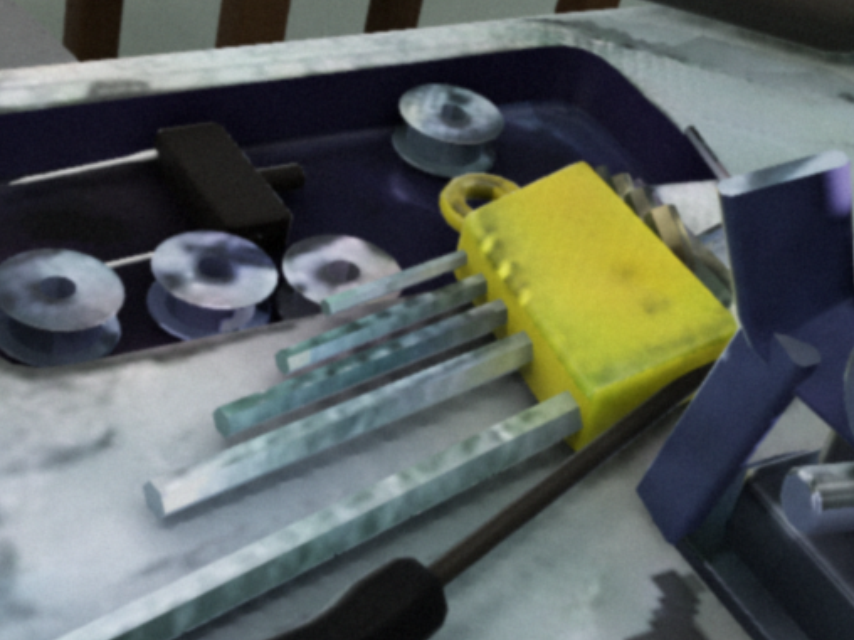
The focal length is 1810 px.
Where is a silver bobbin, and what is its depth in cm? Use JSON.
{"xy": [187, 281], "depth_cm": 31.1}
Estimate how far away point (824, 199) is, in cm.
23.5
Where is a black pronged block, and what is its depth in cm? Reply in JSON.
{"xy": [244, 209], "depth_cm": 33.2}
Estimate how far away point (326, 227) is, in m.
0.349
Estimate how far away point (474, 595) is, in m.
0.263
